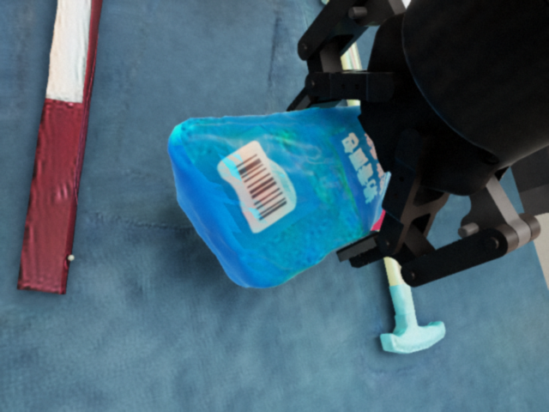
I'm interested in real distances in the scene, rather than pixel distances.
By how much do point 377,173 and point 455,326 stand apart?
0.276m

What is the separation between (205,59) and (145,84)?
0.209ft

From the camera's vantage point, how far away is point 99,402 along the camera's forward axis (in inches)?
11.24

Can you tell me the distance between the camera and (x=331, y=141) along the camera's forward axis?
0.226 meters

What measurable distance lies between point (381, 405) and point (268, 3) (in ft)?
1.309

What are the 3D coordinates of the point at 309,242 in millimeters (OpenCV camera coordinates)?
(18, 19, 224)

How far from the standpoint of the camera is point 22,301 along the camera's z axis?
0.281 metres

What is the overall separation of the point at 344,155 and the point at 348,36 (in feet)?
0.206

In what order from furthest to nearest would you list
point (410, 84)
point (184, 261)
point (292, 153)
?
point (184, 261) → point (292, 153) → point (410, 84)

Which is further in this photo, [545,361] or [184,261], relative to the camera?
[545,361]

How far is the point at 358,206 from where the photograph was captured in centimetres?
23.1

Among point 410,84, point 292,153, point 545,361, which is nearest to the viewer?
point 410,84

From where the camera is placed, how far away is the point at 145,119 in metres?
0.352

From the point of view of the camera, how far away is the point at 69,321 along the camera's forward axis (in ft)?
0.952

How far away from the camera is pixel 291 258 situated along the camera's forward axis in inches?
8.78

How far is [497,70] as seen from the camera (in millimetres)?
129

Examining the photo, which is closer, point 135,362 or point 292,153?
point 292,153

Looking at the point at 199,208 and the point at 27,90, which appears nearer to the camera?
the point at 199,208

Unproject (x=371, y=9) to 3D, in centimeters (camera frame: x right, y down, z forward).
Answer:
(4.4, -8.9, 19.9)

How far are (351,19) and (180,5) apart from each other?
0.796 ft

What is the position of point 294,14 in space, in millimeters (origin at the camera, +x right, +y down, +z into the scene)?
(21, -201, 459)

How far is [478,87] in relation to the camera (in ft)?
0.443
